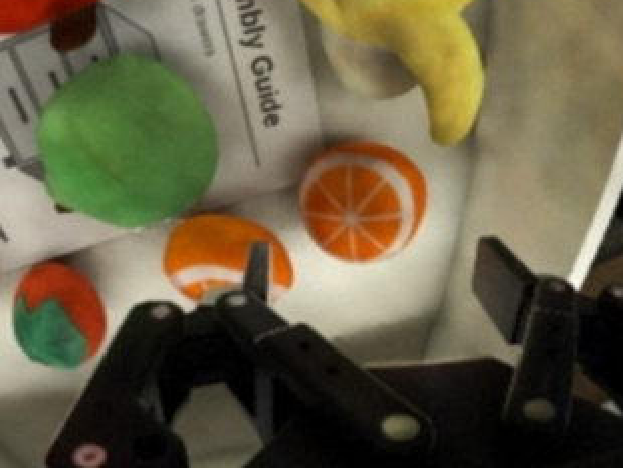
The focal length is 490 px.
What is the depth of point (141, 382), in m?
0.09
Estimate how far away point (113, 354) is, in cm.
9.6
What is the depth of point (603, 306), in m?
0.11
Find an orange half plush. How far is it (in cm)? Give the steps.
Location: (358, 207)
Opposite edges: (299, 203), (425, 203)
Apparent size = 425 - 299 = 126 px
Real size ≈ 5.5 cm
Depth = focal length * real size / apparent size = 490 * 5.5 / 126 = 21.4 cm
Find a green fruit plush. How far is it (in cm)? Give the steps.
Location: (137, 133)
Opposite edges: (86, 68), (162, 220)
Apparent size = sqrt((162 - 86)^2 + (220 - 68)^2) = 170 px
Real size ≈ 5.7 cm
Depth = focal length * real size / apparent size = 490 * 5.7 / 170 = 16.4 cm
